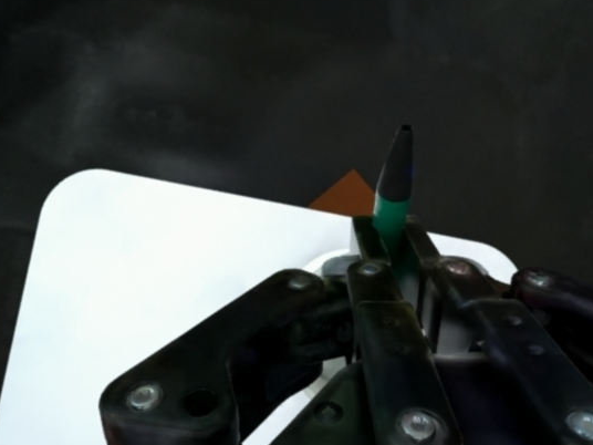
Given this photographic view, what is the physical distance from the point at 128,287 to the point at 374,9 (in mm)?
887

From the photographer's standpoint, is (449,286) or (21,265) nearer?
(449,286)

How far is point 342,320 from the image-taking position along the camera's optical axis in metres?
0.123

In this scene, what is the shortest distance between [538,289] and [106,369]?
31.4cm

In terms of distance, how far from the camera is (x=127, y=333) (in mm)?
355

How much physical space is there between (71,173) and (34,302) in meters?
0.722

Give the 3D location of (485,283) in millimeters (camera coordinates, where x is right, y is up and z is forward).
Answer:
(46, -15, 120)

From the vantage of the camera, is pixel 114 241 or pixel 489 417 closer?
pixel 489 417

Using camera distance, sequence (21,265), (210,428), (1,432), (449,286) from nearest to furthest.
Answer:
(210,428), (449,286), (1,432), (21,265)

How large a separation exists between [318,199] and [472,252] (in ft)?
2.124

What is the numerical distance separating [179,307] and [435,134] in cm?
78.7

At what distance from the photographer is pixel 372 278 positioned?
0.400 ft

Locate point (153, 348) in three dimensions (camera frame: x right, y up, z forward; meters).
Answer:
(-0.101, -0.088, 0.354)

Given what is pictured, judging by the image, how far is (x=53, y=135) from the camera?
40.11 inches

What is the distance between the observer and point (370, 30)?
103.7cm

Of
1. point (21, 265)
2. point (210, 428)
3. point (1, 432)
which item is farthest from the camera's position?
point (21, 265)

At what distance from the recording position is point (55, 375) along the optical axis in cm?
35.2

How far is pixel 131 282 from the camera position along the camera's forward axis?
1.178ft

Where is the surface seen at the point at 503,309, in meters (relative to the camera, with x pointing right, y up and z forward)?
(0.042, -0.018, 0.102)

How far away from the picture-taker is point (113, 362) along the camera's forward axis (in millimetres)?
353

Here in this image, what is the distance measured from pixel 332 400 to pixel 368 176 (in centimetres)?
93.5

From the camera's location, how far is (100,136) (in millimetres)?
1018

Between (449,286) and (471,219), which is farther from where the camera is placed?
(471,219)
